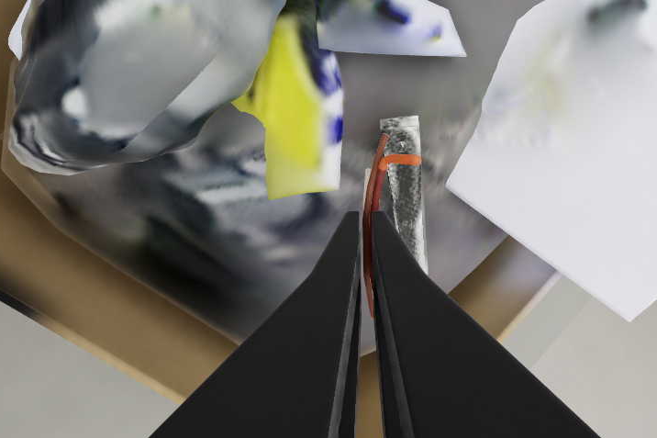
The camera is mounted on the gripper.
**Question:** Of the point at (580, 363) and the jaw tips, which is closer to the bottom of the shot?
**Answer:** The point at (580, 363).

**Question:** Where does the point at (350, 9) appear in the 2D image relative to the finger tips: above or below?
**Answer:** Above.

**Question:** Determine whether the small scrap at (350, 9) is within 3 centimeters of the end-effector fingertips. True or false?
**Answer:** False.

